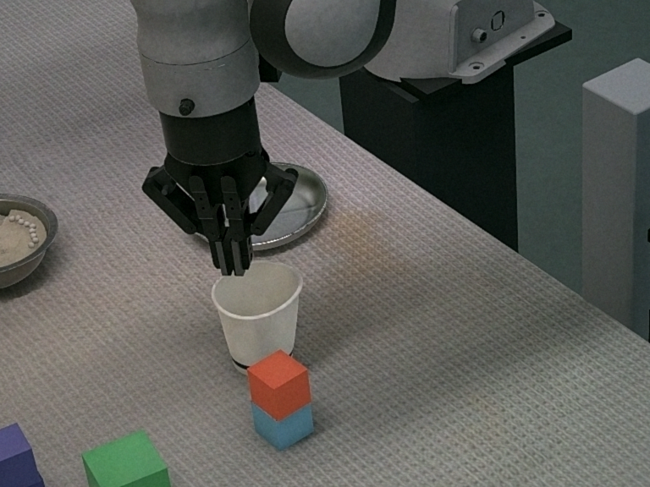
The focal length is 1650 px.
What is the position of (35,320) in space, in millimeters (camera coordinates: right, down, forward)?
(-264, 71, 1506)

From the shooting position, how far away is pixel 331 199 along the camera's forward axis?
1622mm

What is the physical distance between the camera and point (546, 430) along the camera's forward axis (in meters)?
1.327

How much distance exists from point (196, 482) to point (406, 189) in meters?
0.433

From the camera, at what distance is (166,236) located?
5.237ft

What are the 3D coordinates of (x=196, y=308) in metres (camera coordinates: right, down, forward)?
(-0.116, 0.059, 1.500)

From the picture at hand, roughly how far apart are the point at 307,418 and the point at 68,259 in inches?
14.03

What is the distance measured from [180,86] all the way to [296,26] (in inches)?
5.66

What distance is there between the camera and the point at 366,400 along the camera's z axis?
4.517ft

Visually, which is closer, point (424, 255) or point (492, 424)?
point (492, 424)

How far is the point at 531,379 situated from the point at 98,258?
447 millimetres

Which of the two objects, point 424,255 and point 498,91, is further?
point 498,91

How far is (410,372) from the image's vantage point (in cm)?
140.1

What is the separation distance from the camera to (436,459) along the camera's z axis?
1.312 m

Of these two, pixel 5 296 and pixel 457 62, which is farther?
pixel 457 62

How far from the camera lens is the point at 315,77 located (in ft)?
3.800

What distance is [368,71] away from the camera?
182.1 centimetres
